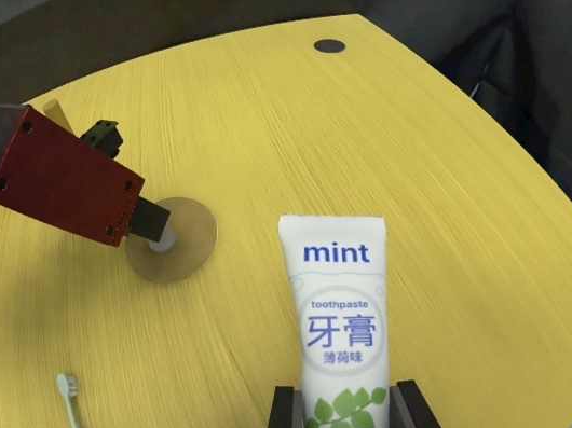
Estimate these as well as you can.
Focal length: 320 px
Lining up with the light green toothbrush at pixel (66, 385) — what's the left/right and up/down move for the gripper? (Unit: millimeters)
left: 216, down: 88
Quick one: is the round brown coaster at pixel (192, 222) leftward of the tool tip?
yes
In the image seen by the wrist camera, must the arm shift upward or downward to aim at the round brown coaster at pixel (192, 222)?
up
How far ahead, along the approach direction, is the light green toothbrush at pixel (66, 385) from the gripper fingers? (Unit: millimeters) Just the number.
78
